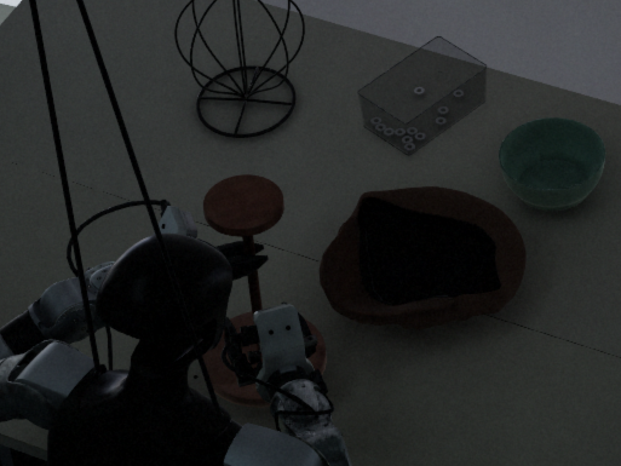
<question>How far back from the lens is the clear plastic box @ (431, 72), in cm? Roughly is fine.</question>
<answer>403</answer>
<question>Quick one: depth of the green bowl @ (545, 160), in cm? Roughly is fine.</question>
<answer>390</answer>
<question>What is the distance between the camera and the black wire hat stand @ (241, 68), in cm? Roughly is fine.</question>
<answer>403</answer>
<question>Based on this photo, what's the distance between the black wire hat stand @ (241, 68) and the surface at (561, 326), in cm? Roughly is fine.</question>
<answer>59</answer>
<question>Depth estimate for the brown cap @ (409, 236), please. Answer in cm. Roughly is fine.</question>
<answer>381</answer>
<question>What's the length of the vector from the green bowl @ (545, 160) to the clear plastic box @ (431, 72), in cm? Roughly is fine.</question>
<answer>22</answer>
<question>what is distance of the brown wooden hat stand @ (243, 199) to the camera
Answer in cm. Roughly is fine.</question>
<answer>347</answer>
